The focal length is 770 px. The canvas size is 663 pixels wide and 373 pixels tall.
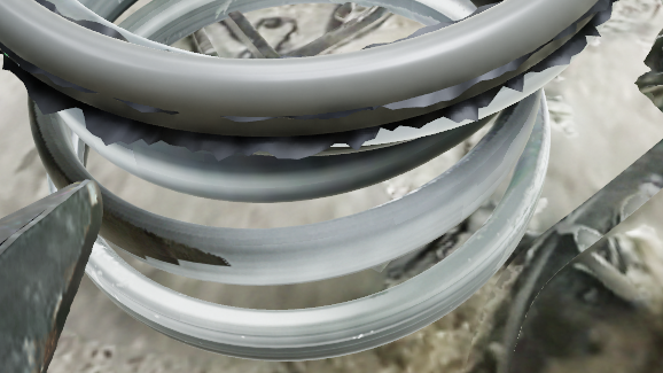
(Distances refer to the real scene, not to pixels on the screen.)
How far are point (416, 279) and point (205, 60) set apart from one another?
0.17m

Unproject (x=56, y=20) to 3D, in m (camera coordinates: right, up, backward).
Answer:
(-0.079, 0.048, -0.219)

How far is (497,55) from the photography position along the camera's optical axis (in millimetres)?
212

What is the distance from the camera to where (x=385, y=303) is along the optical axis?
0.33 metres

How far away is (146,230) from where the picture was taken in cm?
32.3

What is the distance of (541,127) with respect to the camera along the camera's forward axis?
383 millimetres

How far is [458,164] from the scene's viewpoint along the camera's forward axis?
33.3 cm

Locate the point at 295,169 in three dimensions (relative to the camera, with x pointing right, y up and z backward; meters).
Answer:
(-0.014, 0.007, -0.304)

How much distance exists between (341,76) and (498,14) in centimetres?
4.8

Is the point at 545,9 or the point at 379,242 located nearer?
the point at 545,9

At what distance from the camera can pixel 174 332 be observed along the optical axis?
1.128 feet

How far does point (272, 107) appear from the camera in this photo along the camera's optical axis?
0.21 meters

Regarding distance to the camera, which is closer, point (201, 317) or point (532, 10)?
point (532, 10)

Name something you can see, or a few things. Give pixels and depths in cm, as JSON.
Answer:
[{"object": "grey ring", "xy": [204, 255], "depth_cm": 32.0}]

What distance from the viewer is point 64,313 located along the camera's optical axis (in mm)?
111

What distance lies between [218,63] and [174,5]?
281 mm

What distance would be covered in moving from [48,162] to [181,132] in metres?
0.16
